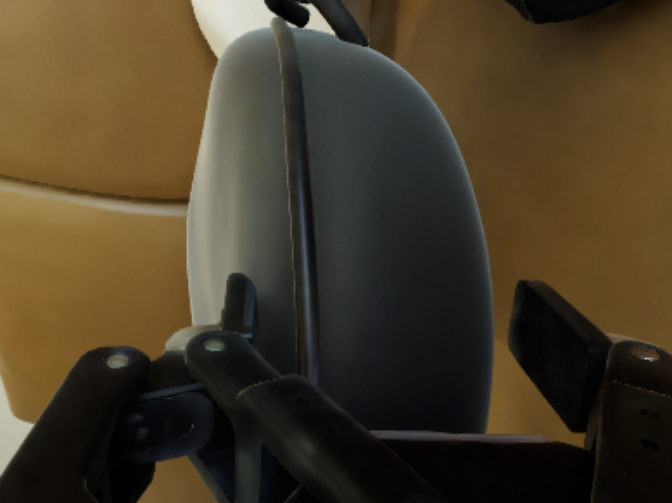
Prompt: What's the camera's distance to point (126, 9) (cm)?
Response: ~45.9 cm

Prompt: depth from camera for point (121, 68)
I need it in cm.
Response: ~49.8 cm

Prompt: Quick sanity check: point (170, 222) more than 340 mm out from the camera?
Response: yep

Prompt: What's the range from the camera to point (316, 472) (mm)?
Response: ~78 mm

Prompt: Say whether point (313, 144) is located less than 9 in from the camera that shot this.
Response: yep

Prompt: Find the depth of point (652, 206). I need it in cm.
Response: ~24.1 cm

